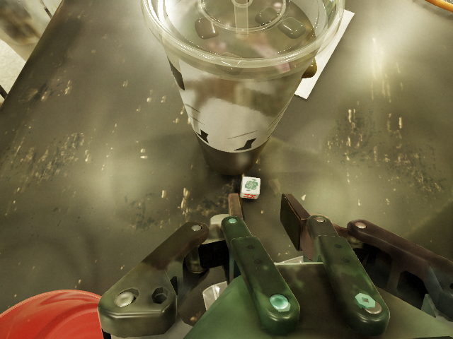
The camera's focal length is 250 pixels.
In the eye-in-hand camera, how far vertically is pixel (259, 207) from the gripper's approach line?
Down by 1.0 inches
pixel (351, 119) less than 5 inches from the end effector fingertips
Nope
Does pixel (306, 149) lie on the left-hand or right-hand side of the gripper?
Right
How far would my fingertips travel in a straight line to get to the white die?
2.0 inches
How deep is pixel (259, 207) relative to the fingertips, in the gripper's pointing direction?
2.1 inches
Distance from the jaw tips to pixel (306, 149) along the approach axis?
3.6 inches
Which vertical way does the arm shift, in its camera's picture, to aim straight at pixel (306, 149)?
Up
